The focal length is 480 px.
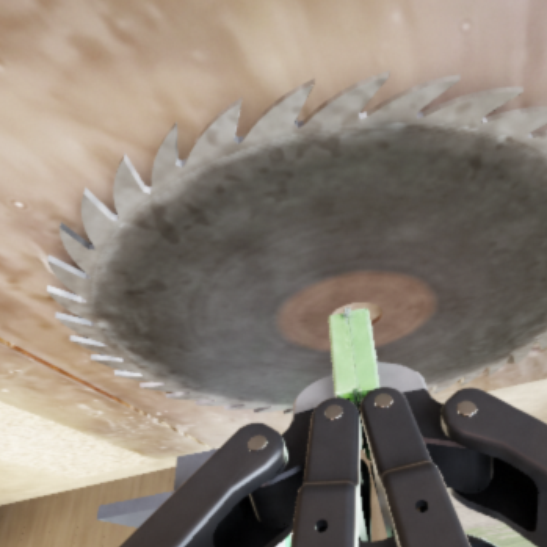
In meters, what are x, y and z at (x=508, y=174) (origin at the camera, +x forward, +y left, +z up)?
(0.165, -0.086, 0.036)

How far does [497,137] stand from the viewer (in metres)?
0.150

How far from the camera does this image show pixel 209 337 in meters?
0.257

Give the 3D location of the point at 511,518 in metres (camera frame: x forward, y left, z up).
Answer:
(0.110, -0.055, -0.056)

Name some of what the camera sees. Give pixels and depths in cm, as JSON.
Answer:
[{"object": "circular saw blade", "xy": [251, 292], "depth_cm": 22.4}]

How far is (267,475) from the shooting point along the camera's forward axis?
114 millimetres

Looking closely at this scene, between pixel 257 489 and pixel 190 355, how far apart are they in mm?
161

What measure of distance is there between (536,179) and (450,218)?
0.115ft

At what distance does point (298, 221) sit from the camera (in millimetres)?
184

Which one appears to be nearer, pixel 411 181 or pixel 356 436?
pixel 356 436

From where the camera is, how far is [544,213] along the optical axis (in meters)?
0.184

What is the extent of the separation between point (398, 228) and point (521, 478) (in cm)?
10.2

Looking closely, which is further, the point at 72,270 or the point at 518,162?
the point at 72,270

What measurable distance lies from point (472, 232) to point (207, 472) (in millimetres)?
139

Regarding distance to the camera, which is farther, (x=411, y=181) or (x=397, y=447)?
(x=411, y=181)

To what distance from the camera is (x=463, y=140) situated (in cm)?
15.1

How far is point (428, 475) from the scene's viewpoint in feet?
0.312

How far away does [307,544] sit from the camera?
9.1 cm
